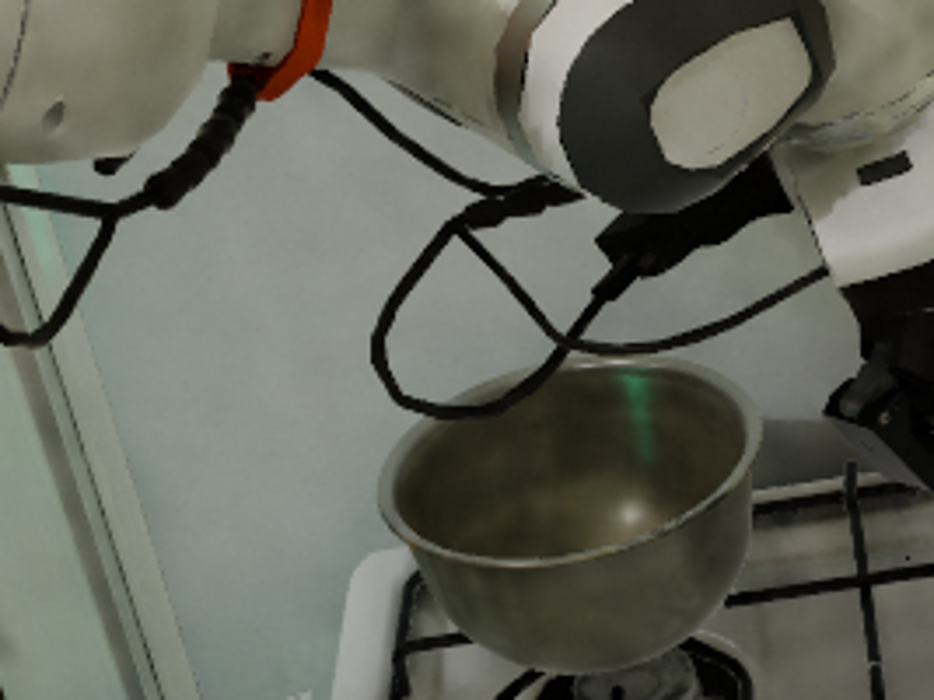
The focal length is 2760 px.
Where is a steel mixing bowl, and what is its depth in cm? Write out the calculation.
Pixel: (613, 477)
Edges: (426, 584), (762, 445)
Size in the image = sqrt((762 - 426)^2 + (584 - 445)^2) = 364 px
Real size: about 16.1 cm
Distance from the camera = focal length * real size / size in the image = 2760 * 16.1 / 364 = 122.1 cm
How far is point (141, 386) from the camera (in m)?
1.460
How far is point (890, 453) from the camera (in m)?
1.118
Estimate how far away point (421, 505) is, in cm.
129.8
